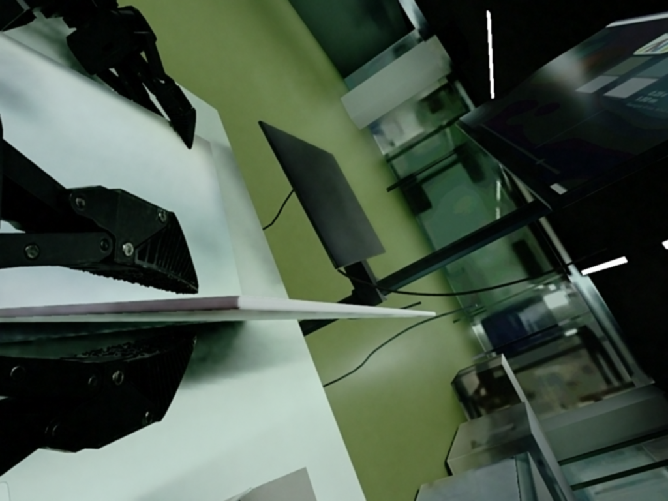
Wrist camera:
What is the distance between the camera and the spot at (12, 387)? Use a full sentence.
Along the camera's viewing axis, the spot at (12, 387) is 8.7 cm out.
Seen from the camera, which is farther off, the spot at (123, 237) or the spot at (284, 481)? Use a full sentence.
Measured from the camera, the farther of the spot at (123, 237) and the spot at (284, 481) is the spot at (284, 481).
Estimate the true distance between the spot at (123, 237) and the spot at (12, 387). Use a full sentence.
A straight line from the spot at (123, 237) to the spot at (12, 387) would be 5.4 cm long.
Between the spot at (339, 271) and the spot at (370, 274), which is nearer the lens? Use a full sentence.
Of the spot at (370, 274) and the spot at (339, 271), the camera is closer to the spot at (339, 271).
